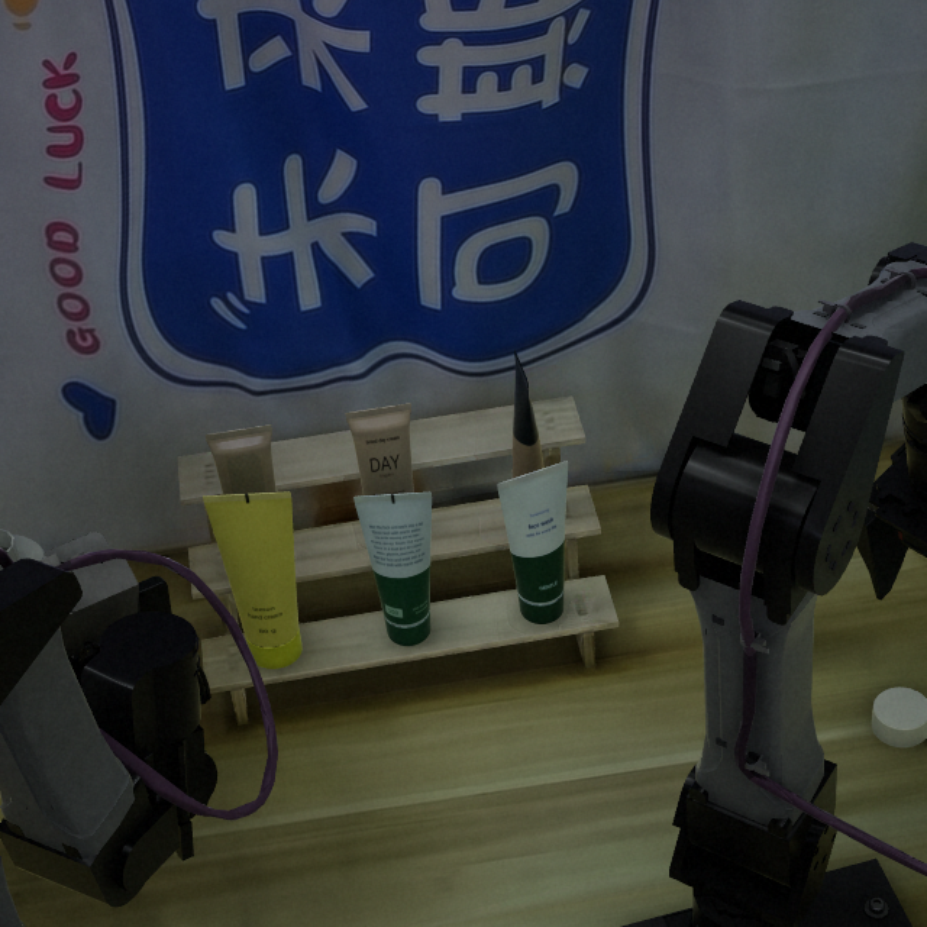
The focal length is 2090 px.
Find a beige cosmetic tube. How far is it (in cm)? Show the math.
Location: (251, 458)
Endpoints: (214, 463), (272, 458)
Span in pixels = sqrt((272 - 214)**2 + (463 - 458)**2) = 58 px
Real span ~ 3.9 cm
Depth = focal length * real span / span in pixels = 2090 * 3.9 / 58 = 140.5 cm
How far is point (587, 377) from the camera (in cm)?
160.5
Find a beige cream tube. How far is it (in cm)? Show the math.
Location: (391, 438)
Endpoints: (356, 455), (409, 447)
Span in pixels = sqrt((409 - 356)**2 + (455 - 447)**2) = 54 px
Real span ~ 3.7 cm
Depth = focal length * real span / span in pixels = 2090 * 3.7 / 54 = 143.2 cm
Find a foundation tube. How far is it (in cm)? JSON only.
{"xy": [523, 452], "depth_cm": 144.5}
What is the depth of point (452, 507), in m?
1.51
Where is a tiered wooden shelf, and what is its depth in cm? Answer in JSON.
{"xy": [361, 649], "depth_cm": 146.6}
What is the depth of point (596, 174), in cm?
148.5
